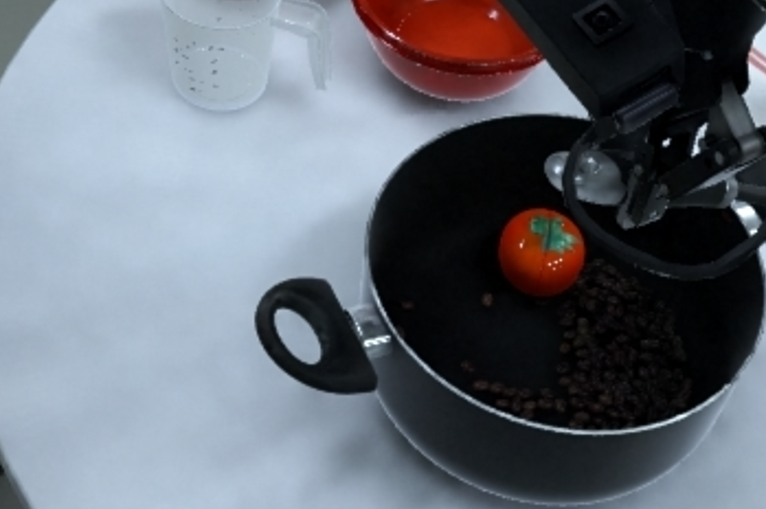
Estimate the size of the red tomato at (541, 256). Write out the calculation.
Physical span: about 5.9 cm
Edges: (541, 208), (541, 295)
Span in pixels = 295 - 208 = 87 px
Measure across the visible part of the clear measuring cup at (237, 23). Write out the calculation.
Physical span: about 10.7 cm
Edges: (166, 38), (322, 7)
Span in pixels = sqrt((322 - 166)^2 + (38 - 7)^2) = 159 px
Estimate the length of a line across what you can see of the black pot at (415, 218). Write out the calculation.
Physical span: about 24.7 cm
Edges: (375, 198), (697, 445)
Span in pixels = sqrt((697 - 375)^2 + (445 - 198)^2) = 406 px
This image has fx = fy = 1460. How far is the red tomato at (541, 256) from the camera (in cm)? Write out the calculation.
Distance = focal length * physical span / span in pixels = 1460 * 5.9 / 87 = 99.0 cm
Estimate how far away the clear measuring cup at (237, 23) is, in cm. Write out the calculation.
Distance = focal length * physical span / span in pixels = 1460 * 10.7 / 159 = 98.3 cm
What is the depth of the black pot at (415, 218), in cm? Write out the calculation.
Distance = focal length * physical span / span in pixels = 1460 * 24.7 / 406 = 88.8 cm
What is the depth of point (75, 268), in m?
0.934
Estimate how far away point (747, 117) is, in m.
0.588
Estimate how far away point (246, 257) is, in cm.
96.3
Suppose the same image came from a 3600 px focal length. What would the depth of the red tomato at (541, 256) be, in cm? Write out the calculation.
Distance = focal length * physical span / span in pixels = 3600 * 5.9 / 87 = 244.1 cm
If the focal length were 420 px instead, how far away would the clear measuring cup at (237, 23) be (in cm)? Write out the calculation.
Distance = focal length * physical span / span in pixels = 420 * 10.7 / 159 = 28.3 cm
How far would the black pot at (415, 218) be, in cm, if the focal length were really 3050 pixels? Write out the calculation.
Distance = focal length * physical span / span in pixels = 3050 * 24.7 / 406 = 185.6 cm
